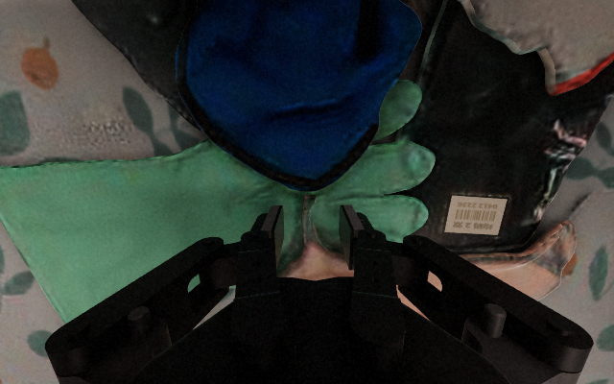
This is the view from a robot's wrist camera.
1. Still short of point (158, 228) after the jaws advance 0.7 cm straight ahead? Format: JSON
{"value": true}
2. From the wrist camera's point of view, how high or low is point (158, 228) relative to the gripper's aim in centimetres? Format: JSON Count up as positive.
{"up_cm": -1.2}
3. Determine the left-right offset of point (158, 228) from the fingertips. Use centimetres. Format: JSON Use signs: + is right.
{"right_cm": -10.4}
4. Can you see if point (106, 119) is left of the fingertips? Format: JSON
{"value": true}
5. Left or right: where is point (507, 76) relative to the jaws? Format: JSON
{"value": "right"}
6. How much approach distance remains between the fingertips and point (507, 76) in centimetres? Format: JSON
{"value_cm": 1.2}
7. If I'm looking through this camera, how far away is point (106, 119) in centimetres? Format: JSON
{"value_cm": 15.9}
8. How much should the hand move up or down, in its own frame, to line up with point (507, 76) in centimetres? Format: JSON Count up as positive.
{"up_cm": 8.2}
